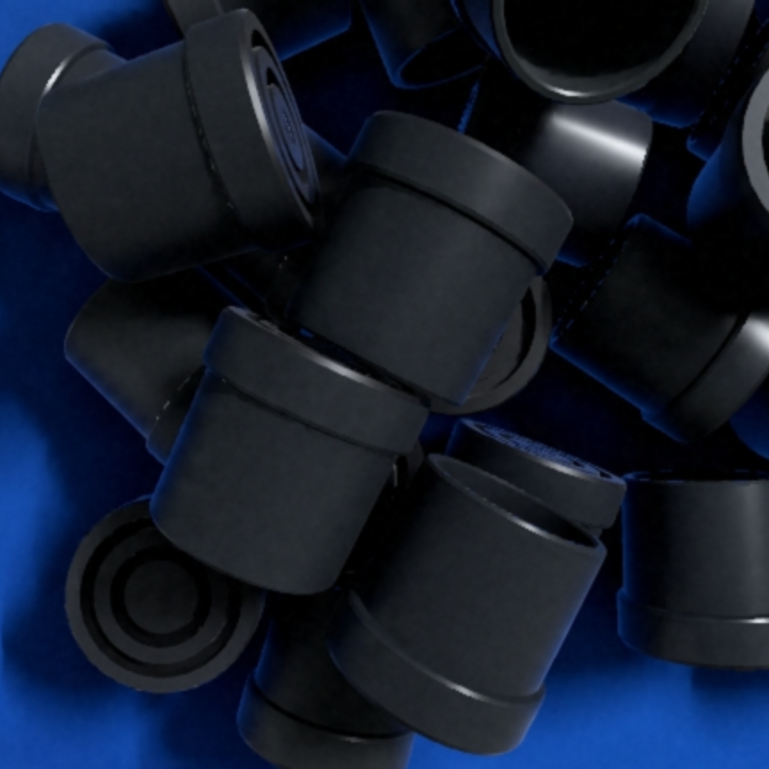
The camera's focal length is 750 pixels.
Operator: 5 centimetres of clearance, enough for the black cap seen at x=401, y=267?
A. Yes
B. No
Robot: A
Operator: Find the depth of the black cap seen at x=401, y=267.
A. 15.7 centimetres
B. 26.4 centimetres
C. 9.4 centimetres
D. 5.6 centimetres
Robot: C
